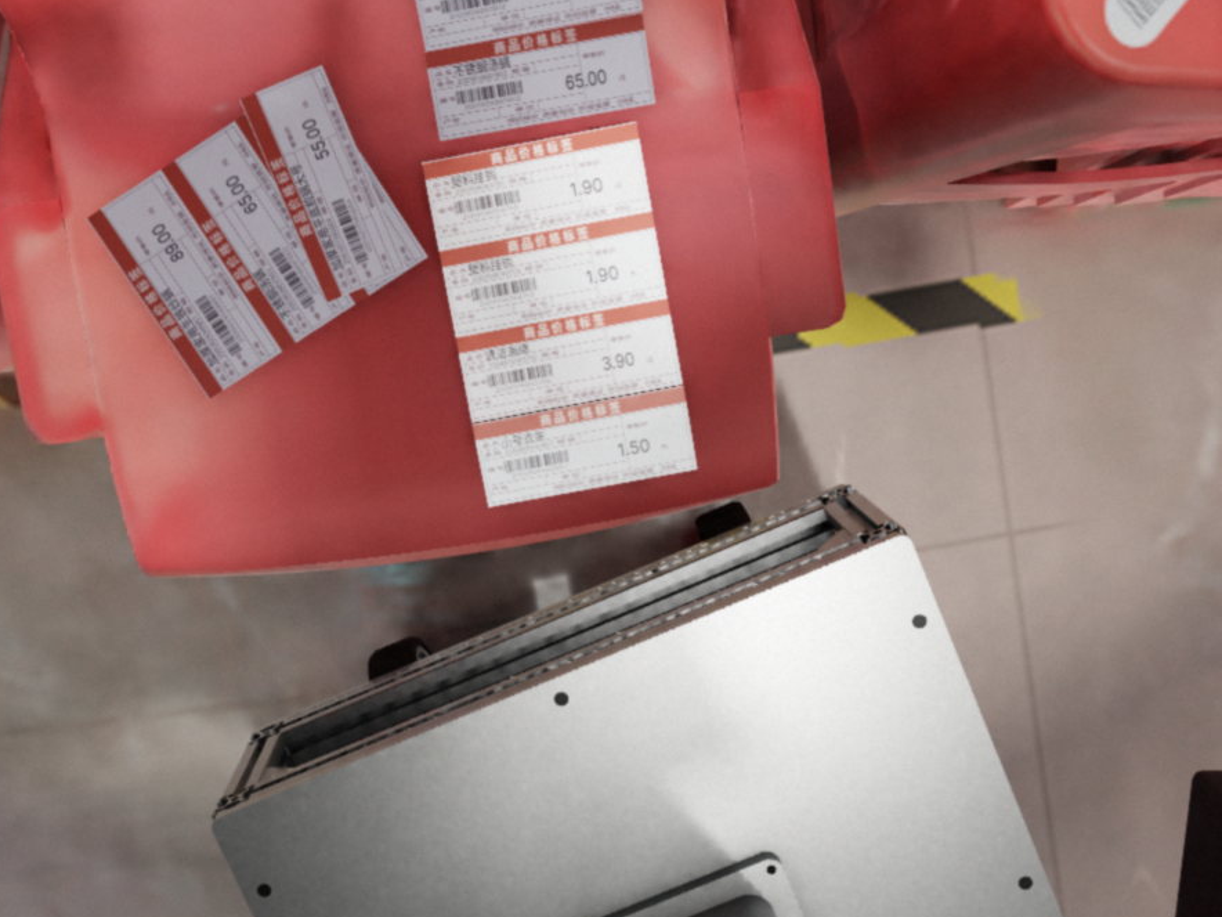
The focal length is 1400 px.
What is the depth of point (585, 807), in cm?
95.1
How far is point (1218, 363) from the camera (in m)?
1.334
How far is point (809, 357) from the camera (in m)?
1.334
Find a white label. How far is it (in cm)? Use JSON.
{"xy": [206, 318], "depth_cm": 60.5}
